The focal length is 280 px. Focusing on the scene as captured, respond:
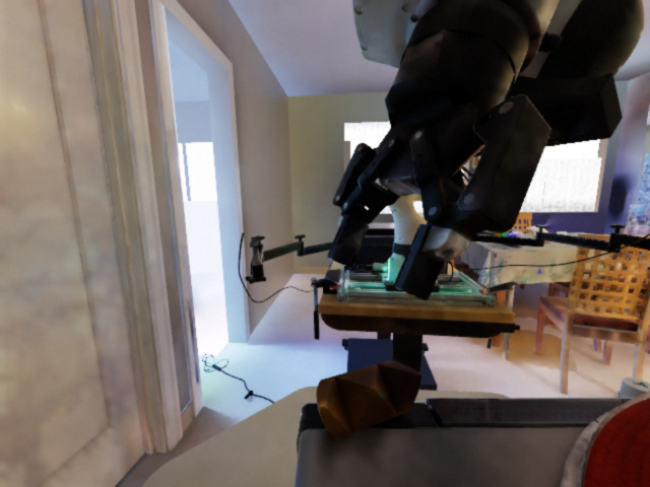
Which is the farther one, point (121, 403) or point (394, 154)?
point (121, 403)

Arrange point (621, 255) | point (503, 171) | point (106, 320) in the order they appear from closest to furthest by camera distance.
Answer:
point (503, 171) → point (106, 320) → point (621, 255)

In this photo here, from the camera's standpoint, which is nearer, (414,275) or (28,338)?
(414,275)

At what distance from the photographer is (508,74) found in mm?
166

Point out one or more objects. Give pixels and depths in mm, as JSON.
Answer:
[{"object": "dining chair", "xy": [577, 279], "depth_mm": 1559}]

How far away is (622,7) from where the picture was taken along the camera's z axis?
21.5 cm

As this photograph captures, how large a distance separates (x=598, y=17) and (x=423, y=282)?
267 millimetres

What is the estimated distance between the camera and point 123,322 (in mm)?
1176

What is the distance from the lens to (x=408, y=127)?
0.20 m

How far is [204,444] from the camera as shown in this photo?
1.677 ft

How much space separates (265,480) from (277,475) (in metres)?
0.02

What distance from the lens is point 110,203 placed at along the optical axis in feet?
3.64

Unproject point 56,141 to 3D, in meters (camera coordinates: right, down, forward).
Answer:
(-0.899, -0.342, 0.931)

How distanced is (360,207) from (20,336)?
1.18 m

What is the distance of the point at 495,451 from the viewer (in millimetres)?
155

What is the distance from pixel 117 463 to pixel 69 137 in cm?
129.8

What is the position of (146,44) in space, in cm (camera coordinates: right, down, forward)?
(-75.3, -84.3, 117.4)

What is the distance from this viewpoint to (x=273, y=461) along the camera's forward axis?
47.8 cm
